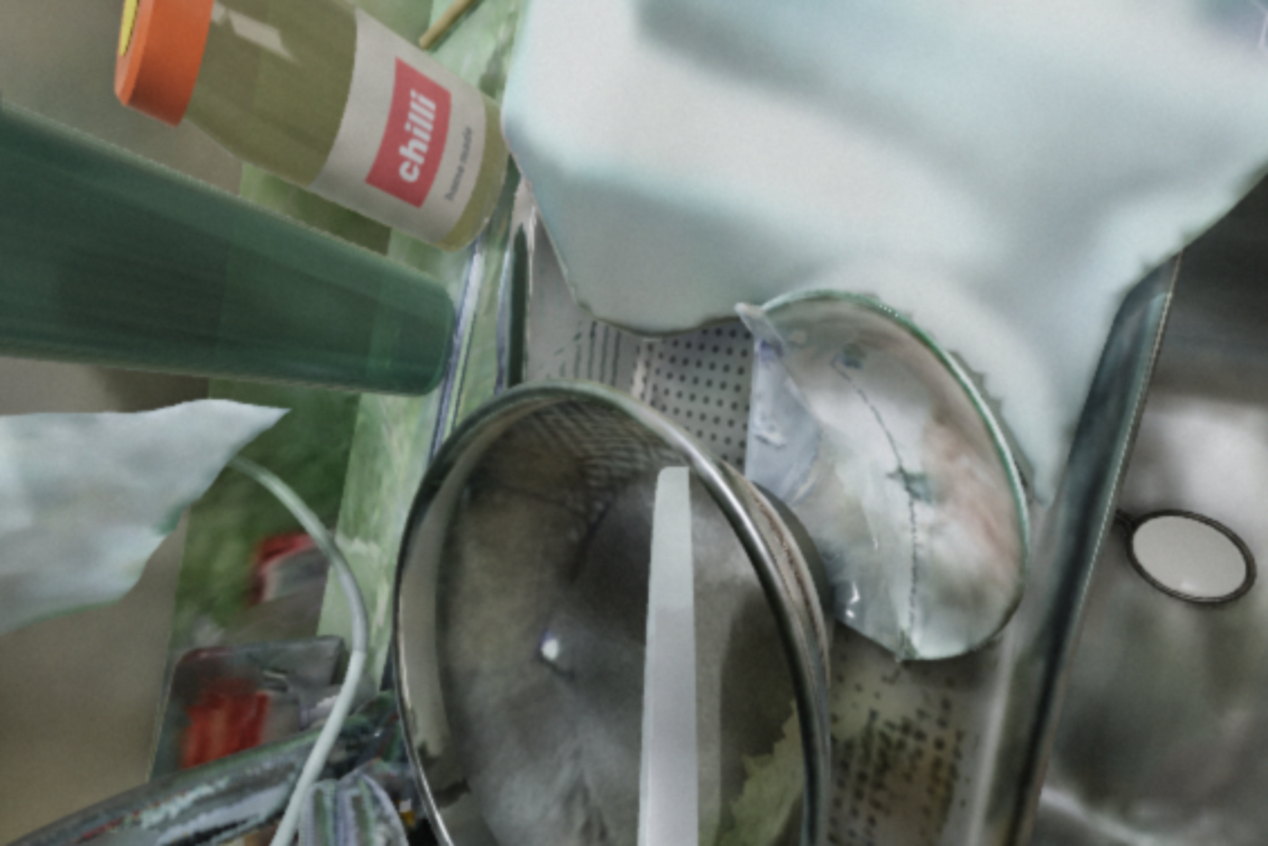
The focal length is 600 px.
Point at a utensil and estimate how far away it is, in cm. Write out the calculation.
Position in the image: (1224, 575)
Edge pixels: (1172, 596), (1193, 511)
Size in the image = √((1193 − 1172)² + (596 − 511)²) = 88 px
Real size ≈ 3.7 cm
Distance from the camera = focal length × real size ÷ size in the image = 600 × 3.7 ÷ 88 = 25.2 cm
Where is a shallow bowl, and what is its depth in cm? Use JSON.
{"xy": [831, 400], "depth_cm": 20.2}
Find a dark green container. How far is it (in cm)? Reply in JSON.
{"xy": [207, 292], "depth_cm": 19.9}
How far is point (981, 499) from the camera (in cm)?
16.9
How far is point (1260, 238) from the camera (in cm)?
18.2
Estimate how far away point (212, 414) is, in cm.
19.6
